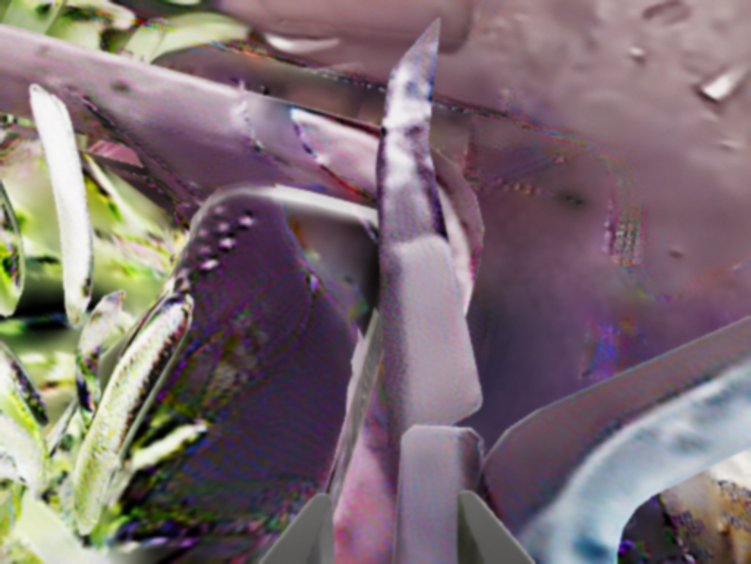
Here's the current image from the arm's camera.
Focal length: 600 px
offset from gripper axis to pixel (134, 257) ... Left by 0.102 m, up by 0.002 m.
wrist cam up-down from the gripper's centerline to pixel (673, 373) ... Up by 0.007 m.
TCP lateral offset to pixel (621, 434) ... Right by 0.054 m.
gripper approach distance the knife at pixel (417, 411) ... 0.043 m.
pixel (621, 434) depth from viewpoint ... 0.141 m.
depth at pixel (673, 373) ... 0.146 m.
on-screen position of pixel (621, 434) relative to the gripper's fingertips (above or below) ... Above.
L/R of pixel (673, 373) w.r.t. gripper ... Right.
